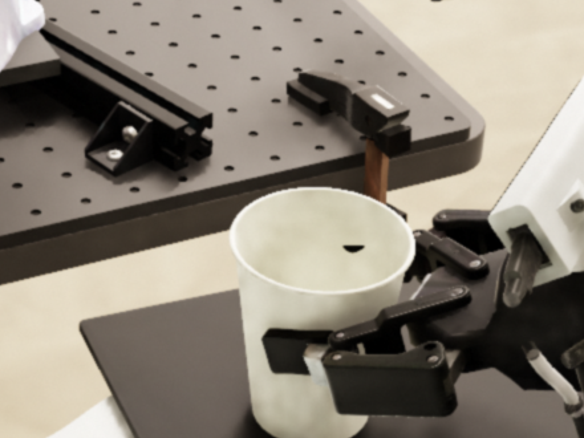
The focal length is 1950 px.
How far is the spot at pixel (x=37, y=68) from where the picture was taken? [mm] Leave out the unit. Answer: 1173
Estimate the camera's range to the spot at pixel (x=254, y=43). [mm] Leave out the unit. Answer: 1279
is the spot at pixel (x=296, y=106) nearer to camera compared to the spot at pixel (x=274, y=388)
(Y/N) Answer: N.
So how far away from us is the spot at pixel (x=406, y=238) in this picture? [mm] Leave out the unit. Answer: 956
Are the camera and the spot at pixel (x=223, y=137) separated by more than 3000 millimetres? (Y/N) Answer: N.
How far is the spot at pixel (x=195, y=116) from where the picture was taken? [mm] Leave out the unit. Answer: 1143
